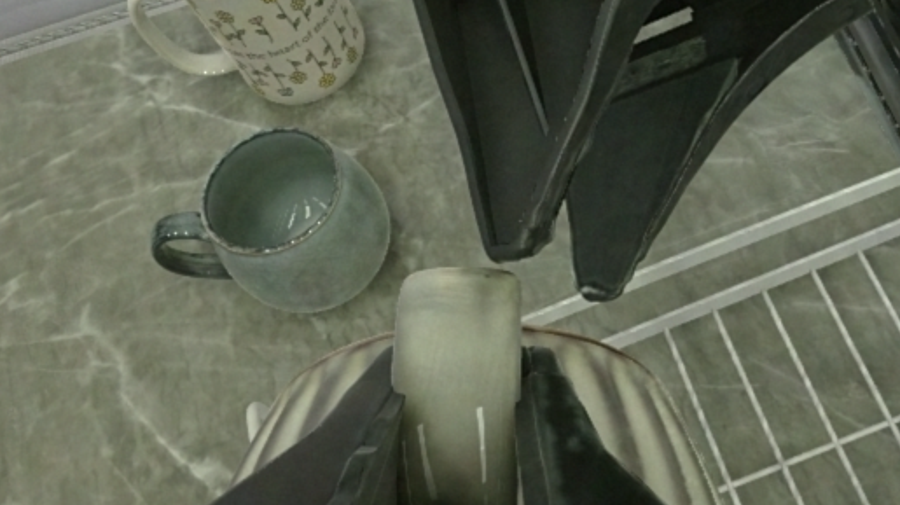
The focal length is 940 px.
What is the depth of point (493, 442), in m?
0.114
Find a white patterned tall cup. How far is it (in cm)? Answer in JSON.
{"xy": [276, 20], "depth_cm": 57.5}
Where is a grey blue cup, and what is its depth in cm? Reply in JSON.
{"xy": [306, 221], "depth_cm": 59.8}
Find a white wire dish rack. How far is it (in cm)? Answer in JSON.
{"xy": [874, 186], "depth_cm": 42.5}
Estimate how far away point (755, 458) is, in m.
0.485
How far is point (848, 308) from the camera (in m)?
0.512
